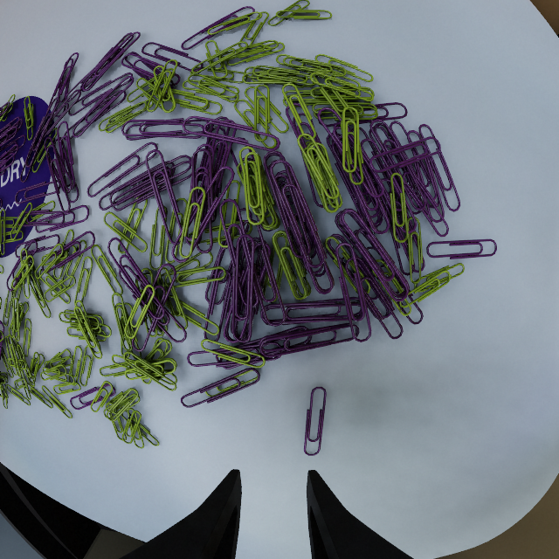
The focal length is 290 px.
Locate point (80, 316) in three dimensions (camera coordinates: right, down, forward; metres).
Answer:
(-0.112, 0.021, 0.134)

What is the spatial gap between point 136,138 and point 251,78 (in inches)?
2.63

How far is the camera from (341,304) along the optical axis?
5.15 inches

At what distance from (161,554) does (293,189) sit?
0.429 ft

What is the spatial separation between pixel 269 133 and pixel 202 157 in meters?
0.03

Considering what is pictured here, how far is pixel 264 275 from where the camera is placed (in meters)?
0.13

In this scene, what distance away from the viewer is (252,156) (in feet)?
0.41

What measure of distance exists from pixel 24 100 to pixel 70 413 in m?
0.23

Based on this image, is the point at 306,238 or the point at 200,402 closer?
the point at 306,238

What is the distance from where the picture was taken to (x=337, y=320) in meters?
0.13

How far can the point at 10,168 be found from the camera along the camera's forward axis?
0.423 feet

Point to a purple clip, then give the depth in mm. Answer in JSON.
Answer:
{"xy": [307, 434], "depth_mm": 144}

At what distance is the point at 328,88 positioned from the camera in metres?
0.12

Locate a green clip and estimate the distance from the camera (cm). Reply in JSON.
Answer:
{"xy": [152, 250], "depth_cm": 13.3}

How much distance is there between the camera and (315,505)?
71 millimetres

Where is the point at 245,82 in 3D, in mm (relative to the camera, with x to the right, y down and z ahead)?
(-17, -97, 117)

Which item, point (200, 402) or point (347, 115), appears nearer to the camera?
point (347, 115)

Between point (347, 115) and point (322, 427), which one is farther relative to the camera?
point (322, 427)

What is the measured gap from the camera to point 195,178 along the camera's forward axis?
0.400 ft
